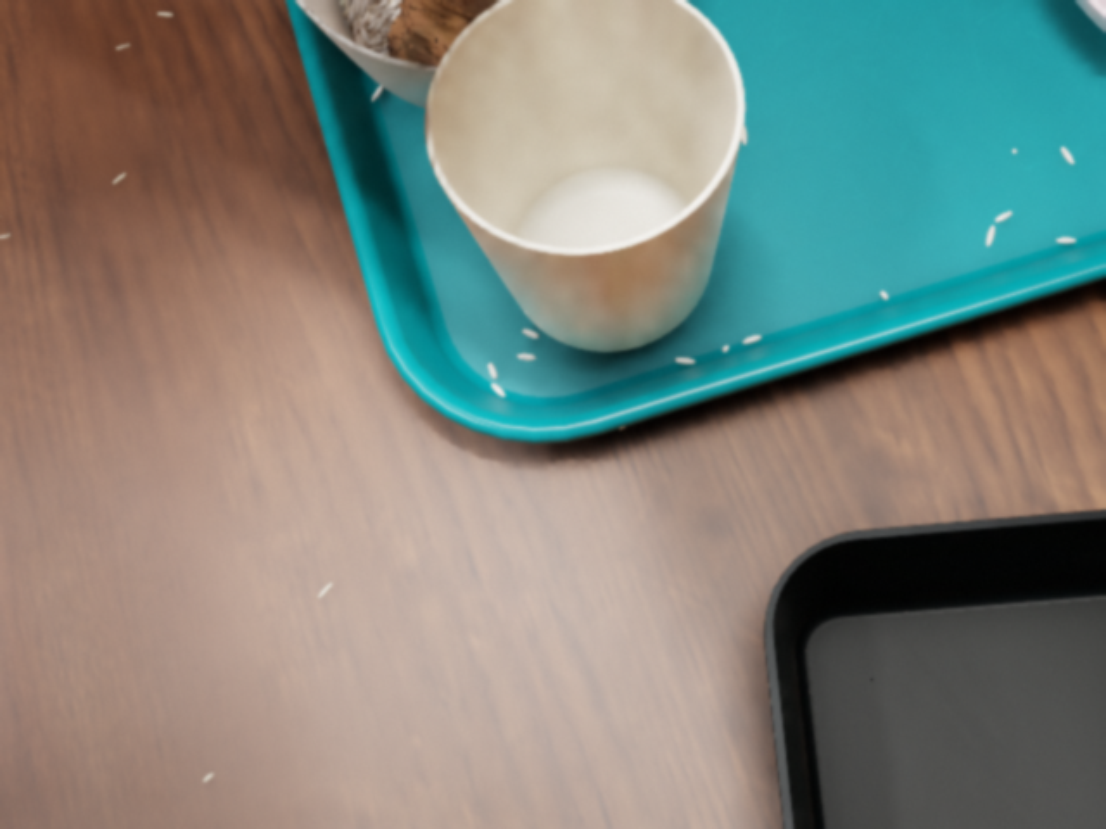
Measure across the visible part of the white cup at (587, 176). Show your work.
Real size ≈ 7.0 cm
Edges: (437, 176), (732, 176)
Size in the image = 732 - 437 = 295 px
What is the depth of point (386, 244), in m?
0.46
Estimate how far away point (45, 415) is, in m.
0.47
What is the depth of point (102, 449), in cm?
46.1
